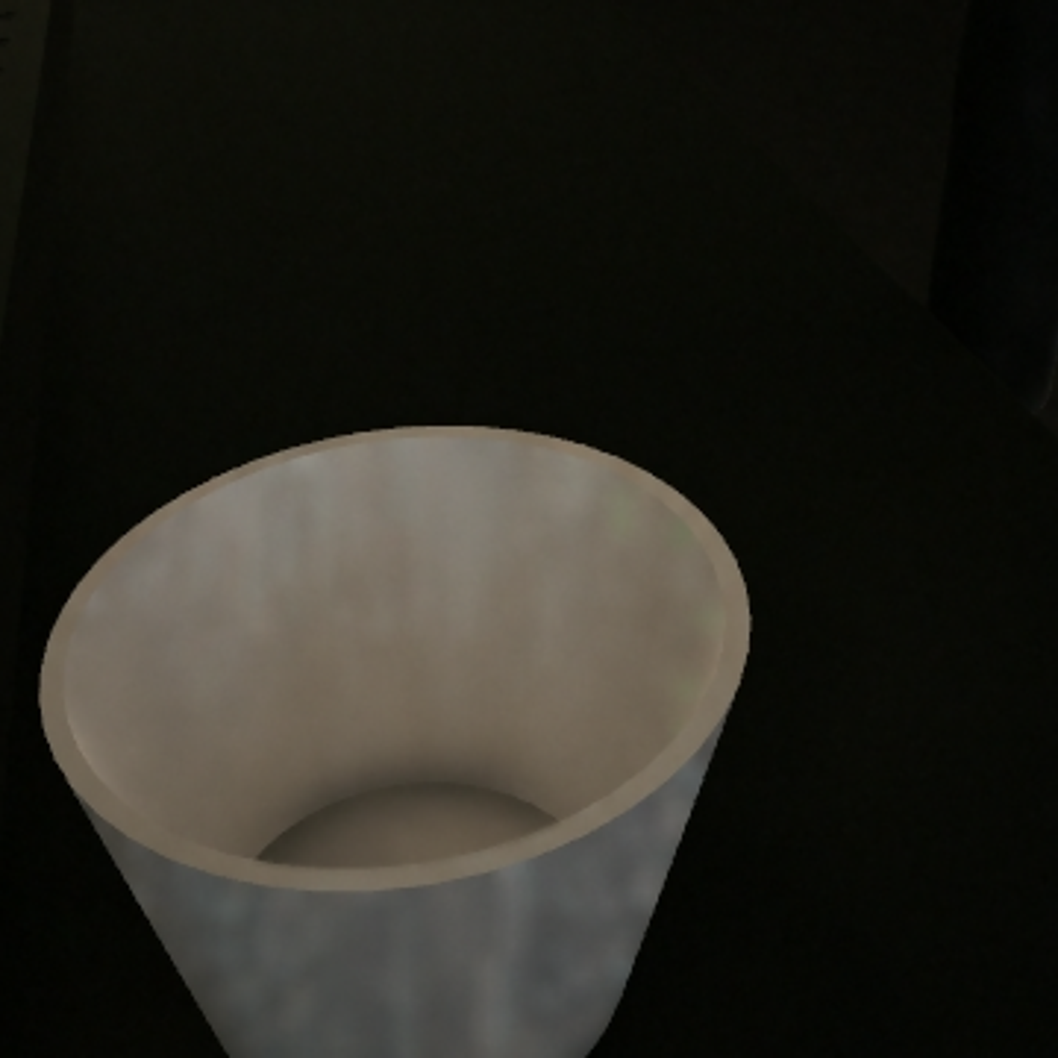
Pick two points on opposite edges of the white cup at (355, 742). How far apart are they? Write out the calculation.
Real size ≈ 5.3 cm
Edges: (47, 742), (717, 742)
Size in pixels = 717 - 47 = 670 px
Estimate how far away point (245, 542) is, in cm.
14.7
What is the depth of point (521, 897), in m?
0.105
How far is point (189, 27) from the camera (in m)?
0.422
